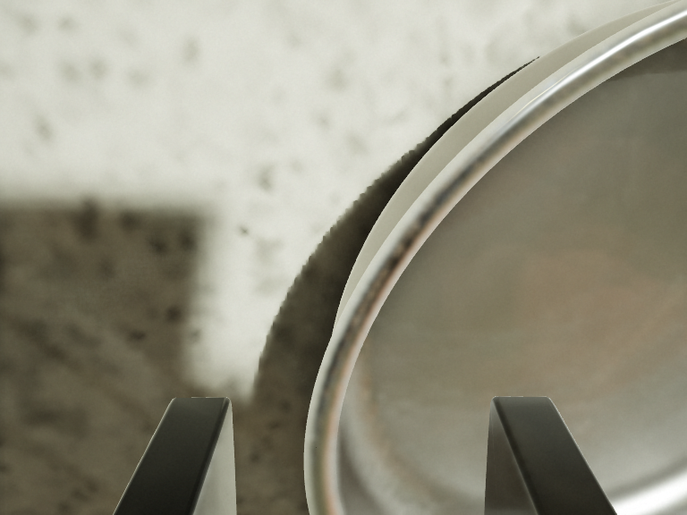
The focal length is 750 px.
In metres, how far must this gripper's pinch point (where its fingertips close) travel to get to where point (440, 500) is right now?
0.069

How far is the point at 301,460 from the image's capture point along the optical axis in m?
0.142

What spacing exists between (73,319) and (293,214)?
3.7cm

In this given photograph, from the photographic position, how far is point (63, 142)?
0.100 metres

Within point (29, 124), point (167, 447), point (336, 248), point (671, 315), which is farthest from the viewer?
point (671, 315)

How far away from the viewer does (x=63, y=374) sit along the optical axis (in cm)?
11.9

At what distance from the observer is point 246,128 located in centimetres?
10.5

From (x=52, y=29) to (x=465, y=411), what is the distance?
3.85 inches

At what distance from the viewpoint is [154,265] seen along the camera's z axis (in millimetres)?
113

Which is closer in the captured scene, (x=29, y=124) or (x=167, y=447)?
(x=167, y=447)

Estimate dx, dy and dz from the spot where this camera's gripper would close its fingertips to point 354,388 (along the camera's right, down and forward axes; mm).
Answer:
(0, -3, 41)

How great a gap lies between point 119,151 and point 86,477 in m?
0.062

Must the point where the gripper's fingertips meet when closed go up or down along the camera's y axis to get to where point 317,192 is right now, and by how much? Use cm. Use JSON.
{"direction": "up", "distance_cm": 3.6}

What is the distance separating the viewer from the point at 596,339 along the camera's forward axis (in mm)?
143

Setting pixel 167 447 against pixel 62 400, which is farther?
pixel 62 400

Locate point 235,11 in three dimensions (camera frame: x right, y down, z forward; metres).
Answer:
(-0.014, -0.032, 0.097)

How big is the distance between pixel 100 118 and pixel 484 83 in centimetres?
5.5

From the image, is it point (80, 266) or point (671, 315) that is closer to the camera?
point (80, 266)

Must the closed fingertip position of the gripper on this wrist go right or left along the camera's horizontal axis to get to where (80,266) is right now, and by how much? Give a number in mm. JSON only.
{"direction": "left", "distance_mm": 41}

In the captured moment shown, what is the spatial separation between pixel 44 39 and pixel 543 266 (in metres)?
0.086

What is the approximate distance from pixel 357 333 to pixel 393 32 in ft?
0.138

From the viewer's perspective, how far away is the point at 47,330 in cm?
11.4

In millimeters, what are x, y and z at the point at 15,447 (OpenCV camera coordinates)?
(-54, 32, 124)

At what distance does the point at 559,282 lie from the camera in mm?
133

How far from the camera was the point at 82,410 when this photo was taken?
4.88 inches

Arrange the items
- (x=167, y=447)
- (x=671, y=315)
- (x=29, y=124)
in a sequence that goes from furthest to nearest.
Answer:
(x=671, y=315) → (x=29, y=124) → (x=167, y=447)

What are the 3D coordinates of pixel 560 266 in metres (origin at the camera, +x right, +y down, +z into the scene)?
(0.038, 0.002, 0.131)
